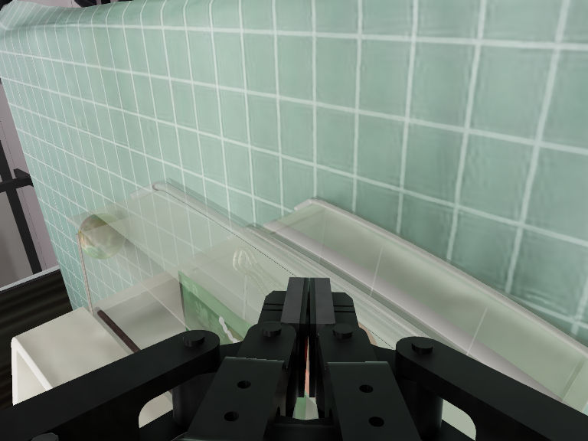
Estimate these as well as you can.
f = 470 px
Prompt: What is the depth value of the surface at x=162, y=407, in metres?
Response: 0.192 m.

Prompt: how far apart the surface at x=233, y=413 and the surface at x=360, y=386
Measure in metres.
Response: 0.023 m.

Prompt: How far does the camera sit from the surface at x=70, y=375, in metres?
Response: 0.203 m.

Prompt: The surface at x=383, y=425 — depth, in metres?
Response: 0.075 m.

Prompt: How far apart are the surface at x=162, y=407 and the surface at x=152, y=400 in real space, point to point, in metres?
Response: 0.006 m.

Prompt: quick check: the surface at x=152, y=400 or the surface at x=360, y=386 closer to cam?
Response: The surface at x=360, y=386.

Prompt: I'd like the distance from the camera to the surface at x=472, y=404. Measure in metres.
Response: 0.091 m.

